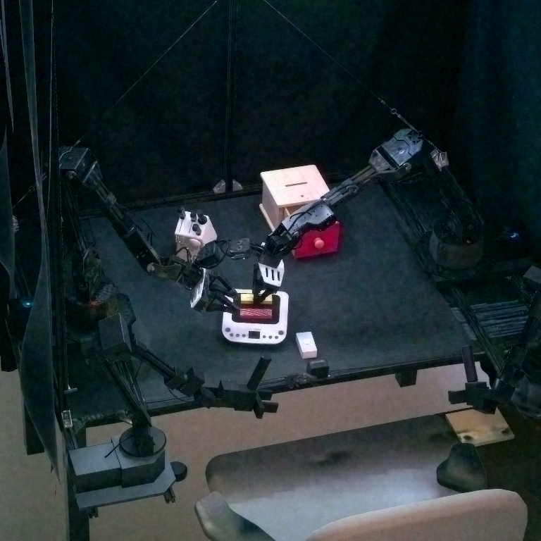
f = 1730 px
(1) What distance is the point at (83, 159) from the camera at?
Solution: Estimated at 3.85m.
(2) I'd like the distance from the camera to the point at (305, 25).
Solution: 4.34m, roughly.
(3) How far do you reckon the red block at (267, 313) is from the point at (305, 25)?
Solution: approx 0.75m
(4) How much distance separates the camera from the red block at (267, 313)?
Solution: The camera is 4.12m from the red block at (267, 313).
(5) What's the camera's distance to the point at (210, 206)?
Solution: I'd say 4.53m.
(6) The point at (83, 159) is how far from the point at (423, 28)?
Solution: approx 1.08m
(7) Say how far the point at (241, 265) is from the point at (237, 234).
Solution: The distance is about 0.13m.
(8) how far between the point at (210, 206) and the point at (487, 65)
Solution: Around 0.81m.
